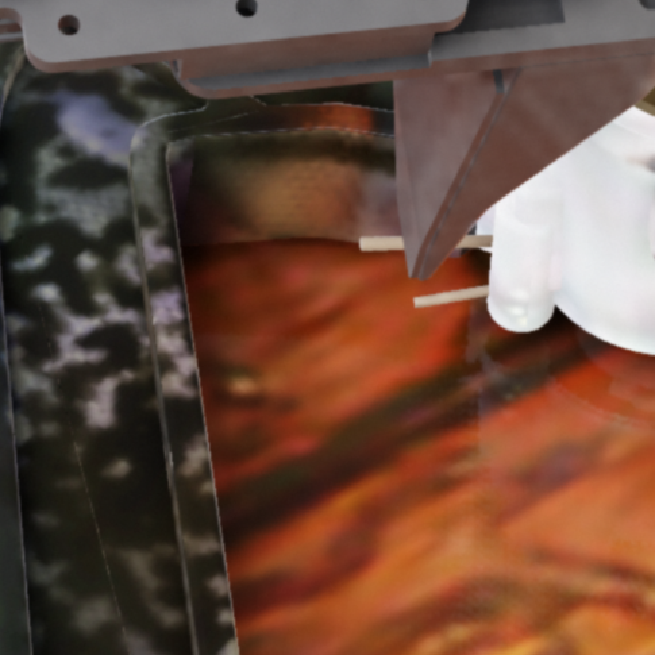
Pixel [546, 258] and pixel [547, 2]: which one is nearer to the camera?
Answer: pixel [547, 2]
distance pixel [238, 50] and pixel [122, 615]
Answer: ~5.9 inches
Is the camera closer to pixel [238, 50] than to pixel [122, 615]? True or false?
Answer: true
how far away is pixel [593, 539] from the camera in this shot
Answer: ~26.2 inches
Tell me how far into the scene pixel [192, 544] sits, measured from the camera.
Answer: ~24.9 inches
What is the distance between the camera and pixel [47, 295]?
Answer: ~26.3 inches
